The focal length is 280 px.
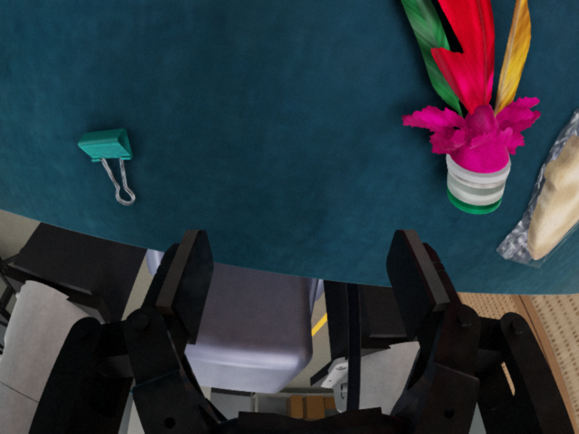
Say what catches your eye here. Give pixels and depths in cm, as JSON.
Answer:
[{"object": "colourful feather shuttlecock", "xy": [466, 79], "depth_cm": 10.7}, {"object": "teal binder clip", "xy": [93, 146], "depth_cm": 13.8}]

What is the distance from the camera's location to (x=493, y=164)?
0.119m

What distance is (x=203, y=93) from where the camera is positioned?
13.4 cm

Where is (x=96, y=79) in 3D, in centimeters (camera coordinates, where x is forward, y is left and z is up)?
(12.1, 11.0, 7.9)

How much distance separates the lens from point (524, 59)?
0.088 metres

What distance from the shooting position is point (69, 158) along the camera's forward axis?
154 millimetres

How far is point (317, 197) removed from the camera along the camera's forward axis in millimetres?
183

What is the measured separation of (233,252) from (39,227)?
0.338 metres

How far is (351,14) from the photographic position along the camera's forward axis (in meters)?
0.108

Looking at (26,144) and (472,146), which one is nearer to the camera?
(472,146)

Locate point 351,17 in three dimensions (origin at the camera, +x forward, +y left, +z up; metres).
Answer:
(0.109, -0.030, 0.095)

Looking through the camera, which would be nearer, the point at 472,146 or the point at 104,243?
the point at 472,146

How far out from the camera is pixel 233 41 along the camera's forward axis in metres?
0.117

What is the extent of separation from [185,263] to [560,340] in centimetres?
113.6

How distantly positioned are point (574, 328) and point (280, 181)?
108.7cm

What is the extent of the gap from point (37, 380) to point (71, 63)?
323mm

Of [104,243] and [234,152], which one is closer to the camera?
[234,152]

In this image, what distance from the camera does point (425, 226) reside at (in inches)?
7.97
